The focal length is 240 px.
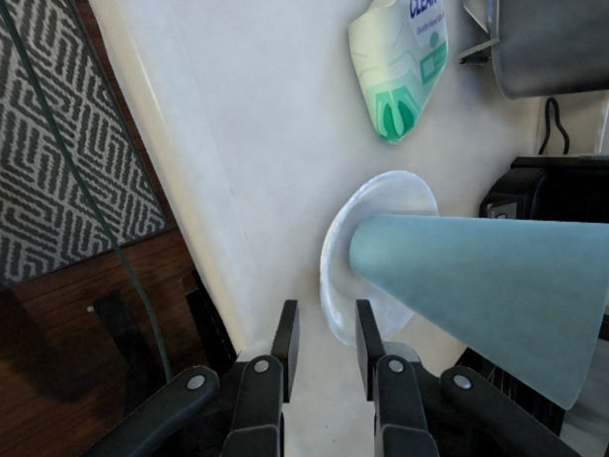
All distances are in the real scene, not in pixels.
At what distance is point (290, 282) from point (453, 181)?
0.236 m

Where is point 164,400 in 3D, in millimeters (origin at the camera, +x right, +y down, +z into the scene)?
(-37, 46, 73)

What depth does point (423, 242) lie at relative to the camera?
138 millimetres

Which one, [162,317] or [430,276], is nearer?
[430,276]

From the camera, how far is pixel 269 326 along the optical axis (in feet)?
0.572

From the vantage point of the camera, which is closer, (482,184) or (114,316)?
(482,184)

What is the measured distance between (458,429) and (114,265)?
1.074m

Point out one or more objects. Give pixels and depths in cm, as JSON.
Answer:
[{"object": "light teal cup", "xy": [489, 271], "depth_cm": 10.6}]

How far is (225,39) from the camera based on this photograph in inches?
4.76

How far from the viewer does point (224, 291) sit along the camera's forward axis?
0.502ft

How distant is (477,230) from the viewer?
12.2 cm

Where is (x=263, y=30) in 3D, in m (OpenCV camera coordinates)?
(-0.022, -0.111, 0.129)

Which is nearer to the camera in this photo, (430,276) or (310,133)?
(430,276)

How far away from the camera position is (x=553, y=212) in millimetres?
393

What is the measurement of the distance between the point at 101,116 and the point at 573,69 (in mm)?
1062

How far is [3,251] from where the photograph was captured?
0.755 m

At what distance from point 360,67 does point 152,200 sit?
93.4cm

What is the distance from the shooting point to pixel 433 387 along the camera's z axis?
0.076 m
